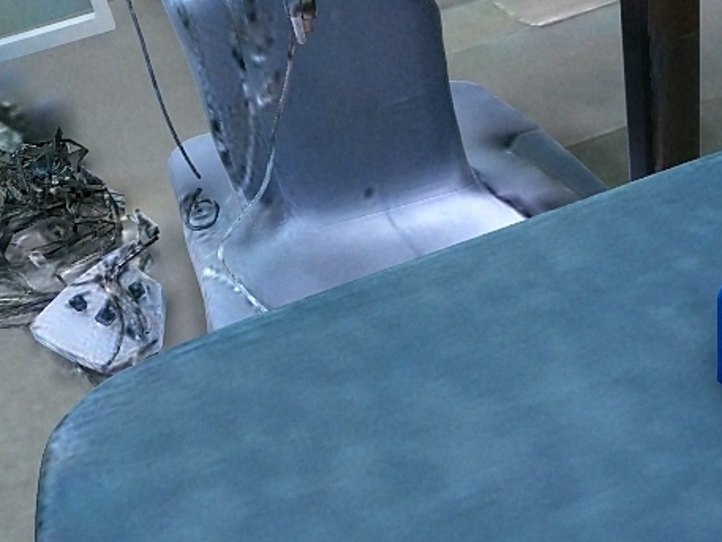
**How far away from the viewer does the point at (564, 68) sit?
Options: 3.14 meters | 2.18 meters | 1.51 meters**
2.18 meters

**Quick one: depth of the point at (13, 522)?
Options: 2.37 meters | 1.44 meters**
1.44 meters

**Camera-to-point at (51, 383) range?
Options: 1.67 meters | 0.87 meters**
1.67 meters

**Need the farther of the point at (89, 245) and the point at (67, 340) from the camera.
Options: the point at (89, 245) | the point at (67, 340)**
the point at (89, 245)

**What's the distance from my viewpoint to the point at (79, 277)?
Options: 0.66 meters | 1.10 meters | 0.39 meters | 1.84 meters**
1.84 meters

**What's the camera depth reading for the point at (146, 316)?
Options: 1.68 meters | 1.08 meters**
1.68 meters

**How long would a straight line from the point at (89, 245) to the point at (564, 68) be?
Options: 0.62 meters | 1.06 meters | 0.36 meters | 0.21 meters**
1.06 meters

